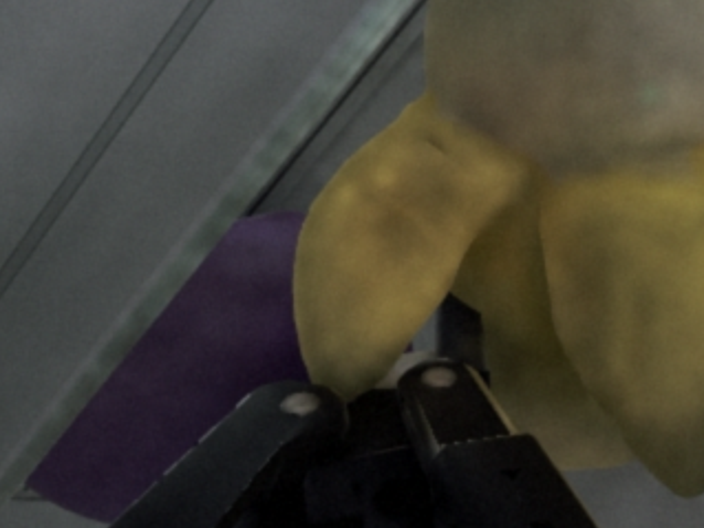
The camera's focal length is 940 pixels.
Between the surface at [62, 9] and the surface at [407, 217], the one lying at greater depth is the surface at [407, 217].
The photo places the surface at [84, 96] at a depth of 10.3 cm.
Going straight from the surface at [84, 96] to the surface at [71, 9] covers 1.4 cm.
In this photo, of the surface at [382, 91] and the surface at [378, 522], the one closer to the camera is the surface at [378, 522].
